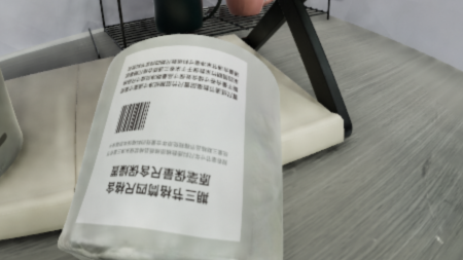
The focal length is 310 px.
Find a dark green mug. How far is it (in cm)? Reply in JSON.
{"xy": [172, 9], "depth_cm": 47.2}
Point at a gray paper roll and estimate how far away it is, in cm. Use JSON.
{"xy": [167, 219], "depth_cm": 9.5}
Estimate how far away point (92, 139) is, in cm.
13.1
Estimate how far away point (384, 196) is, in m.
0.225
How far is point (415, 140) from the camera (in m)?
0.287
